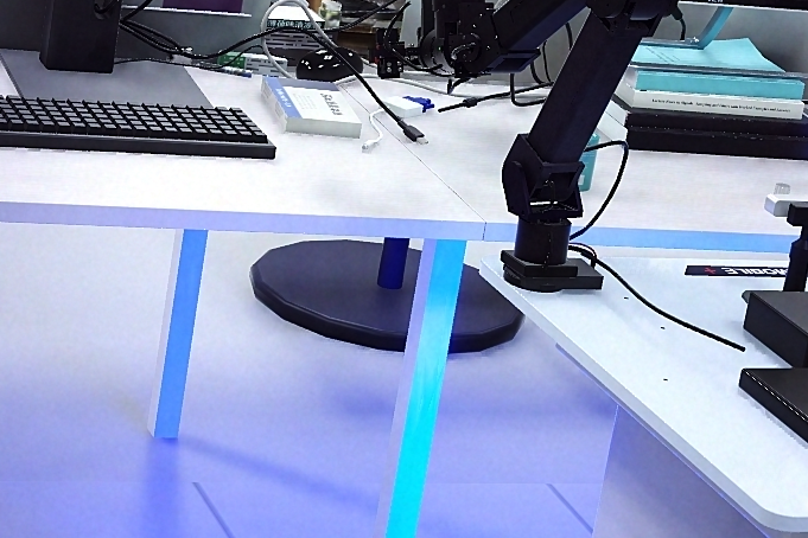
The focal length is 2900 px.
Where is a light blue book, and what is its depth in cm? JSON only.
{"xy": [708, 87], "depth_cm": 392.8}
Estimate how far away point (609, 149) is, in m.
3.856
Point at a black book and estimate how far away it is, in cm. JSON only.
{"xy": [791, 127], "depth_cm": 395.9}
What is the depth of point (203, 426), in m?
4.688
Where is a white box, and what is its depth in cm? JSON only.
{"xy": [298, 113], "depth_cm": 369.6}
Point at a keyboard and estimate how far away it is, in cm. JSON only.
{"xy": [127, 130], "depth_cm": 348.3}
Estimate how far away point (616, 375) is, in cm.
305.9
